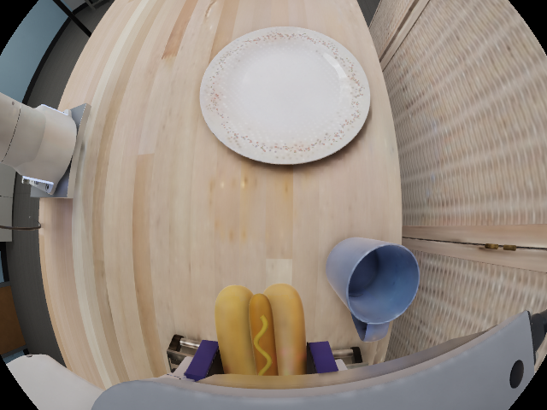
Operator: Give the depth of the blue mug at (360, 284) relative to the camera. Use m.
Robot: 0.267 meters.
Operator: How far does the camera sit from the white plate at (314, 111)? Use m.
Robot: 0.288 meters.
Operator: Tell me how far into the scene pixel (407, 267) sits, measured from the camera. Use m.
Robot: 0.193 meters.
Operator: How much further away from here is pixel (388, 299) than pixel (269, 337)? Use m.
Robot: 0.123 meters.
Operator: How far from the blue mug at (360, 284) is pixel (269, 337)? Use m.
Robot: 0.228 meters.
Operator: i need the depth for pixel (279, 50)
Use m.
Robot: 0.297 meters.
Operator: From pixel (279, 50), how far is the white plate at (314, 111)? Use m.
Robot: 0.133 meters.
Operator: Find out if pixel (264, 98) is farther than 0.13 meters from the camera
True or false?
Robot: True.
